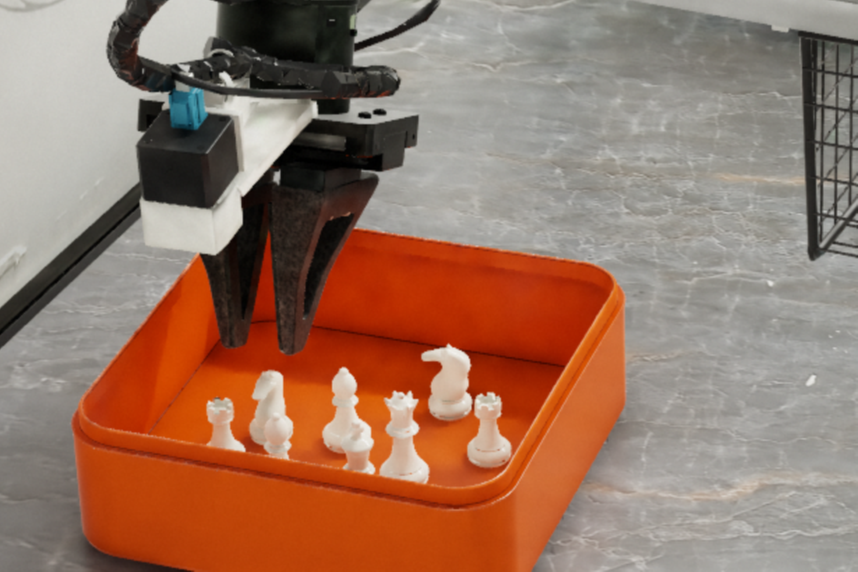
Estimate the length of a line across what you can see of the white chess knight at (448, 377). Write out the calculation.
Real span ≈ 3.2 cm
Endpoints: (444, 347), (454, 419)
Apparent span = √((454 - 444)² + (419 - 347)²) = 73 px
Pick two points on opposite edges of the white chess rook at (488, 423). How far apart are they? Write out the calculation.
Real span ≈ 3.1 cm
Endpoints: (488, 392), (488, 467)
Apparent span = 467 - 392 = 75 px
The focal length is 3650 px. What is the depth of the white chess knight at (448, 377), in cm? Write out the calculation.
Depth = focal length × real span / apparent span = 3650 × 3.2 / 73 = 160.0 cm
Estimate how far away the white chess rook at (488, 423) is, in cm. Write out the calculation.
Depth = focal length × real span / apparent span = 3650 × 3.1 / 75 = 150.9 cm
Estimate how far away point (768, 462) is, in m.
1.504
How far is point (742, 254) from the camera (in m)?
1.650
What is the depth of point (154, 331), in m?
1.526
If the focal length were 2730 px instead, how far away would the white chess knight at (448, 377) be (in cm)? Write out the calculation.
Depth = focal length × real span / apparent span = 2730 × 3.2 / 73 = 119.7 cm
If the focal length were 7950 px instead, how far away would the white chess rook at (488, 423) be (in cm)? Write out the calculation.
Depth = focal length × real span / apparent span = 7950 × 3.1 / 75 = 328.6 cm
